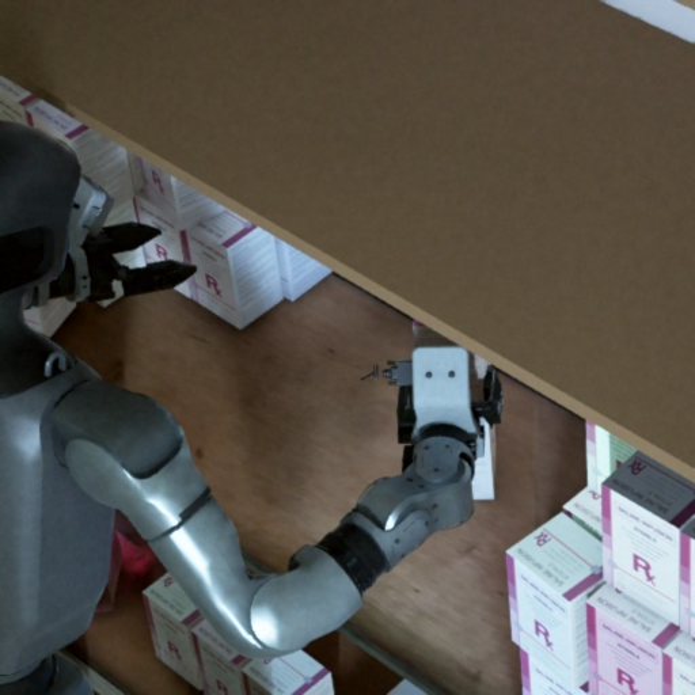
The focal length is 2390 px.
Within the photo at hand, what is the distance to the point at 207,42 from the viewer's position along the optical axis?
2.028 meters

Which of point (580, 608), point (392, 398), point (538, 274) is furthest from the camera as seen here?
point (392, 398)

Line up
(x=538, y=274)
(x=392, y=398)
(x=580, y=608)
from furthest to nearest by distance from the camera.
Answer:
(x=392, y=398)
(x=580, y=608)
(x=538, y=274)

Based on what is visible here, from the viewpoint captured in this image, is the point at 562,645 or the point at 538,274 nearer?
the point at 538,274

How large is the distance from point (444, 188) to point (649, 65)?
21.9 centimetres

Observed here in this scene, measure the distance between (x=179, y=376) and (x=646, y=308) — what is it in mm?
802

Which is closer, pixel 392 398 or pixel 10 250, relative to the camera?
pixel 10 250

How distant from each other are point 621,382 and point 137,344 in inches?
35.19

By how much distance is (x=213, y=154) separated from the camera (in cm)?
191.7

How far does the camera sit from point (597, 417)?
1670mm

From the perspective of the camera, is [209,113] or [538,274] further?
[209,113]

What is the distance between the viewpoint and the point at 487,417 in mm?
2135

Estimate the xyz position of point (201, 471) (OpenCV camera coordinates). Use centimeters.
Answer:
(-14.2, 12.1, 233.8)

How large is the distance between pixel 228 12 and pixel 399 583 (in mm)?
548

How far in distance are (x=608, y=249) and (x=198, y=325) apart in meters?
0.787

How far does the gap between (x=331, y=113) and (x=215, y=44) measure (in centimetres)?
14.6

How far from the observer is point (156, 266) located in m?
2.278

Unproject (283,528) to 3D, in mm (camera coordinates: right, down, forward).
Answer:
(-61, 172, 2273)

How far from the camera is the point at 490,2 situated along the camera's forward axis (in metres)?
2.033

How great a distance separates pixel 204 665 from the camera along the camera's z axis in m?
2.629

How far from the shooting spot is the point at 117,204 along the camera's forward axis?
2465mm

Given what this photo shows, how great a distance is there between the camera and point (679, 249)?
178.3cm

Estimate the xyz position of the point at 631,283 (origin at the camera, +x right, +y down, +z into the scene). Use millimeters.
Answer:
(209, -47, 1760)
